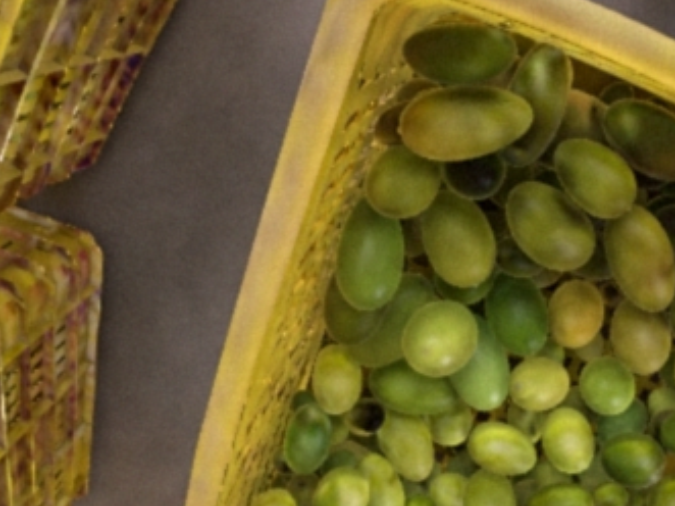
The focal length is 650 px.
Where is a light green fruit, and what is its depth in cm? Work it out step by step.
Location: (449, 341)
Endpoints: (414, 312), (464, 362)
Size in pixels = √((464 − 414)² + (362 − 312)²) = 71 px
Real size ≈ 4.3 cm
Distance from the camera = focal length × real size ÷ size in pixels = 650 × 4.3 ÷ 71 = 39.4 cm
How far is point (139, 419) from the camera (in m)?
0.657
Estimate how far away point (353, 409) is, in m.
0.474
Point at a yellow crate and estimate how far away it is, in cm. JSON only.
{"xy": [60, 292], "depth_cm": 52.6}
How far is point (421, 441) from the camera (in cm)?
48.0
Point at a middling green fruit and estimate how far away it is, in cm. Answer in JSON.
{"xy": [631, 456], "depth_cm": 39.5}
